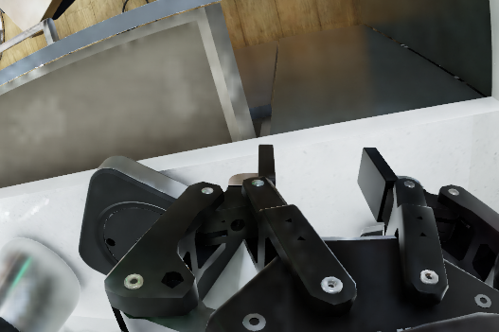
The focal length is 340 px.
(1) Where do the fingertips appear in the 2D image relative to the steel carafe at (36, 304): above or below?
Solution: The fingertips appear above the steel carafe at (36, 304) in the 2D image.
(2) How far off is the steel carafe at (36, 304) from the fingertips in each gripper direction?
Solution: The TCP reaches the steel carafe at (36, 304) after a tool-frame translation of 0.34 m to the left, 0.26 m down and 0.09 m forward.
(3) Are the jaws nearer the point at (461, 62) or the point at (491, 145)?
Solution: For the point at (461, 62) versus the point at (491, 145), the item nearer the tool tip is the point at (491, 145).
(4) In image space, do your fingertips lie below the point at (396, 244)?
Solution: No.
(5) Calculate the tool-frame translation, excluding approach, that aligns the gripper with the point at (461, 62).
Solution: To center the point at (461, 62) on the tool axis, the gripper moves 0.25 m to the right and 0.02 m up.
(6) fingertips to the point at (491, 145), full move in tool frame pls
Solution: The TCP reaches the point at (491, 145) after a tool-frame translation of 0.22 m to the right, 0.05 m down and 0.13 m forward.
